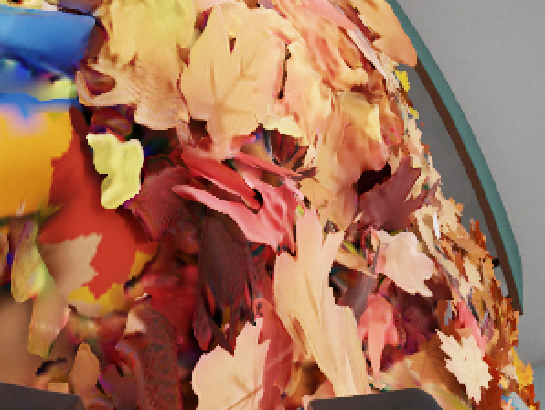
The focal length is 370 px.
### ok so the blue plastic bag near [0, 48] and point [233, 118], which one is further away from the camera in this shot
point [233, 118]

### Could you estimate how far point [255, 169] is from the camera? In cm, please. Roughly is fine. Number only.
24

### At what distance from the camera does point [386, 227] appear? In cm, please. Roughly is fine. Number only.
38

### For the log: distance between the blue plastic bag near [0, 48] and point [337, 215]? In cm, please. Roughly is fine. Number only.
30

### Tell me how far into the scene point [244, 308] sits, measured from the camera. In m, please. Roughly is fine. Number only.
0.16

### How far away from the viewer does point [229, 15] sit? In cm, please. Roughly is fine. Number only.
26

